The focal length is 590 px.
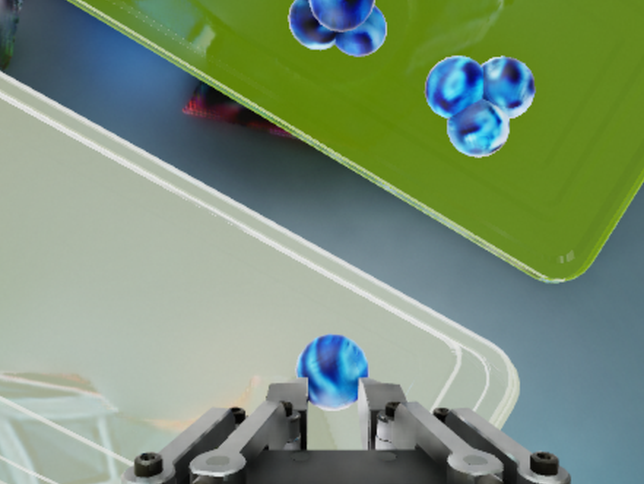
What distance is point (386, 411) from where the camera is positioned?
16.2 cm

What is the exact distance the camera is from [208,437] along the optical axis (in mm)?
134

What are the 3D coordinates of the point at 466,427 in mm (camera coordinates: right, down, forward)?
(35, 44, 139)

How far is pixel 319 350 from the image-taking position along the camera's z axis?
0.216 m

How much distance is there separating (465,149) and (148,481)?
210 millimetres

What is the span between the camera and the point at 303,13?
26.3 cm

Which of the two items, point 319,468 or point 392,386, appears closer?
point 319,468

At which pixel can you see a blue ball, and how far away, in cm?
(338, 357), 21.4 cm

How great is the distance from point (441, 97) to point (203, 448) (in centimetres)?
19.3

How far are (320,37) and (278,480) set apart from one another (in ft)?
0.656

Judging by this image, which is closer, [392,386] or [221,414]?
[221,414]

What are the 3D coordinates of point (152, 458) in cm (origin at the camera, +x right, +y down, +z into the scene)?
(-3.3, 4.2, 11.5)

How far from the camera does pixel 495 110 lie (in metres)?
0.268

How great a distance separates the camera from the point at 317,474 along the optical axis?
126 mm

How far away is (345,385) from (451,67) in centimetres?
14.8

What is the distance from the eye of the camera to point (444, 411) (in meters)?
0.159

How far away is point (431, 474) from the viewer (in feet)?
0.413
